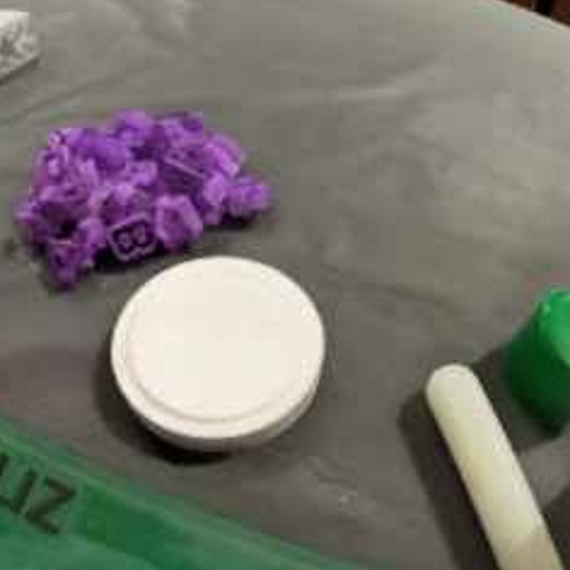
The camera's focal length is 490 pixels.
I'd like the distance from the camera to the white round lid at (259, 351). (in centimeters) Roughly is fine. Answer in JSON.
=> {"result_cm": 22}
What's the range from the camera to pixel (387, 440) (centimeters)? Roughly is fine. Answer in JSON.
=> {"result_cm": 21}
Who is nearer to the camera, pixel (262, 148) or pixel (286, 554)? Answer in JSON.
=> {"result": "pixel (286, 554)"}
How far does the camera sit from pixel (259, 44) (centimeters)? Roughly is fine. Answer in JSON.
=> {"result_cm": 47}
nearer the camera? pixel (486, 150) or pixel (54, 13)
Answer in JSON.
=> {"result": "pixel (486, 150)"}
